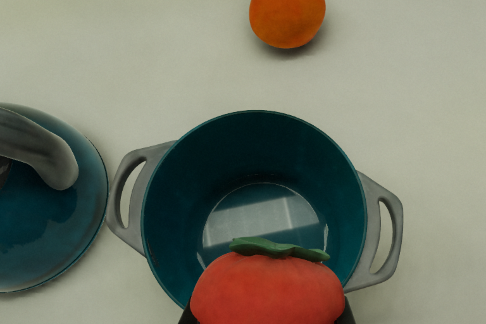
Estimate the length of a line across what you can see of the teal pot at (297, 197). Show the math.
Real size ≈ 14.4 cm
Edges: (105, 220), (392, 192)
Size in pixels = sqrt((392 - 105)^2 + (220 - 192)^2) = 288 px
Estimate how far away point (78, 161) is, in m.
0.273
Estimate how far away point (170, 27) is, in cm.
34.5
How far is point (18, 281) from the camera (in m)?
0.264
